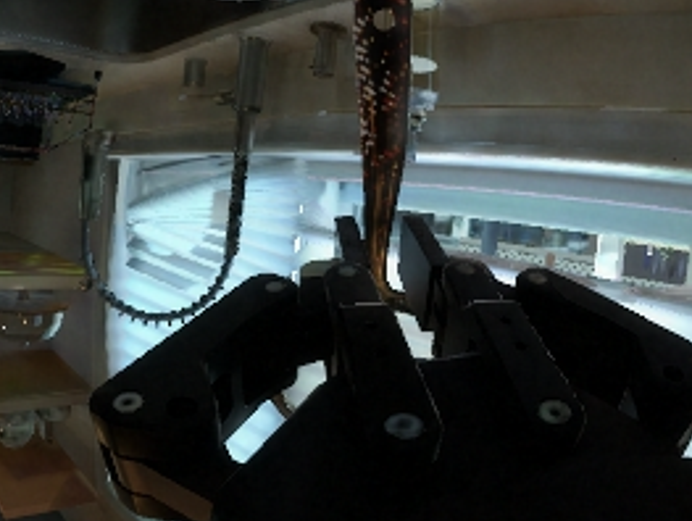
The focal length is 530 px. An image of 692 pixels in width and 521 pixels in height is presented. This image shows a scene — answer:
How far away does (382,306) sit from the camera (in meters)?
0.106

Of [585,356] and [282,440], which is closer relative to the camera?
[282,440]

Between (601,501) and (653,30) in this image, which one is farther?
(653,30)

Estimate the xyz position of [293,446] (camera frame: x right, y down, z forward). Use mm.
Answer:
(-8, 29, 79)

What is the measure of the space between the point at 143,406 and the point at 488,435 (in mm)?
58

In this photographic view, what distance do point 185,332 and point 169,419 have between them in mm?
26

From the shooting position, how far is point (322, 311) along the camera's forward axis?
0.404 feet

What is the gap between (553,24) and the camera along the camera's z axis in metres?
0.532

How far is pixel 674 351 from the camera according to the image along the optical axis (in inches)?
3.92

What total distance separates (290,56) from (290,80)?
4.2 centimetres

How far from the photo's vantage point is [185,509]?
80 millimetres

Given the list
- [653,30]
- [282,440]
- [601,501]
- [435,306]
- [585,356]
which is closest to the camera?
[601,501]

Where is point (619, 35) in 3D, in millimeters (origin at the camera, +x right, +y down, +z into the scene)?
(303, -239, 483)

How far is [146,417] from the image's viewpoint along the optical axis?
7.9cm

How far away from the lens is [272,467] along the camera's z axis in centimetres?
7.5

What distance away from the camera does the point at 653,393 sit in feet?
0.302

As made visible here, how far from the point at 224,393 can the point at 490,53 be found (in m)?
0.590

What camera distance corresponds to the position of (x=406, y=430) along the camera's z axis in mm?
75

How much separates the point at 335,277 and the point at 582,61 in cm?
52.1

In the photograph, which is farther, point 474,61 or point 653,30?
point 474,61

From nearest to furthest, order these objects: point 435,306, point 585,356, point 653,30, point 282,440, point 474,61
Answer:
1. point 282,440
2. point 585,356
3. point 435,306
4. point 653,30
5. point 474,61

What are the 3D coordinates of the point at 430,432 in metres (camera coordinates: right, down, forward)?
(0.013, 0.025, 0.074)

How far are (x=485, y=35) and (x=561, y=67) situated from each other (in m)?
0.110
